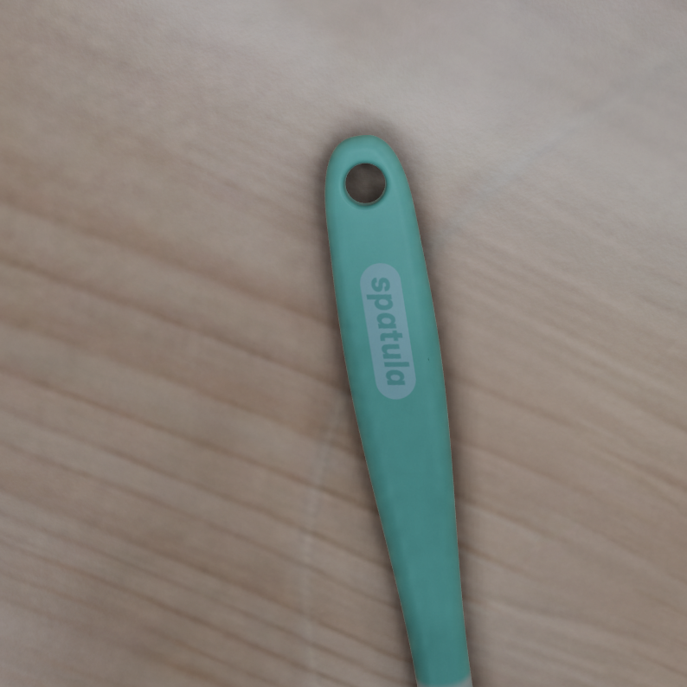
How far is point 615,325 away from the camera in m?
0.19

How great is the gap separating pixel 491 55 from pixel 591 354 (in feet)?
0.19

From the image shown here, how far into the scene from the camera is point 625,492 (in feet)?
0.64

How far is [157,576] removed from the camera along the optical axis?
19.5cm

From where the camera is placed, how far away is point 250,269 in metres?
0.18

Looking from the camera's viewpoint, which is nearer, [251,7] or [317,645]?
[251,7]

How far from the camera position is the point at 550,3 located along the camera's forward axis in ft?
0.57

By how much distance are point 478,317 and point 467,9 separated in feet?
0.18

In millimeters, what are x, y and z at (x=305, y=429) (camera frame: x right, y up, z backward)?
(-7, -16, -190)

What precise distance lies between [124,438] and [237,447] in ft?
0.07

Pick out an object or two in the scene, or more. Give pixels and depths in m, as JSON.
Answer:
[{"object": "teal spatula", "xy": [401, 355], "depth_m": 0.178}]

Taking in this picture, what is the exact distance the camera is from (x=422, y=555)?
0.613 ft

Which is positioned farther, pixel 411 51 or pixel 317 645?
pixel 317 645

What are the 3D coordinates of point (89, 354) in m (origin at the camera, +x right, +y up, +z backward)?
(-0.047, -0.002, -0.186)

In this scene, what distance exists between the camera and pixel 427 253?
0.18 meters

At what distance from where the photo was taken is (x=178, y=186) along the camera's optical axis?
18.0cm
